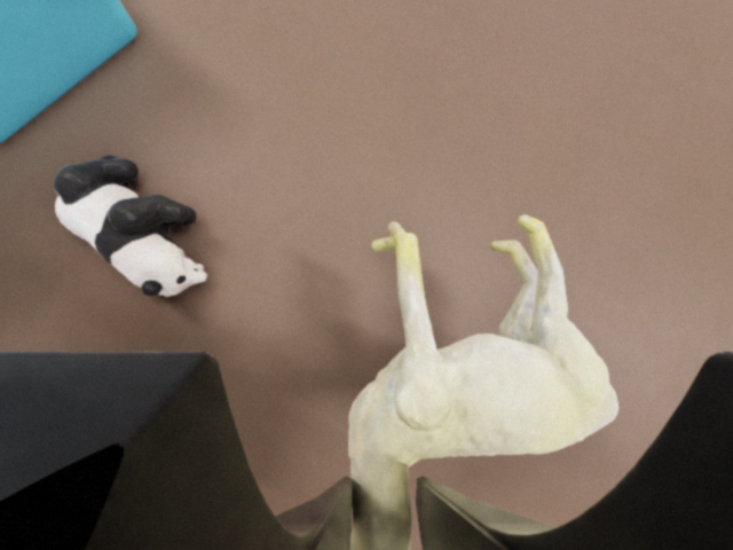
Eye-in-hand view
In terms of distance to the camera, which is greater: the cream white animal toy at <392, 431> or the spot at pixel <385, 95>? spot at pixel <385, 95>
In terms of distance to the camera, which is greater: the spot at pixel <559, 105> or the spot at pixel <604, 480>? spot at pixel <559, 105>
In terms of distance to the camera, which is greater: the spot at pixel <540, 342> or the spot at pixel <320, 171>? spot at pixel <320, 171>
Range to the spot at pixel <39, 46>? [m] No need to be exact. 0.20
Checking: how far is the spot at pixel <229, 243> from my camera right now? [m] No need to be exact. 0.22
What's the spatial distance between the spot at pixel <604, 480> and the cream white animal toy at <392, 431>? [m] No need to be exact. 0.18
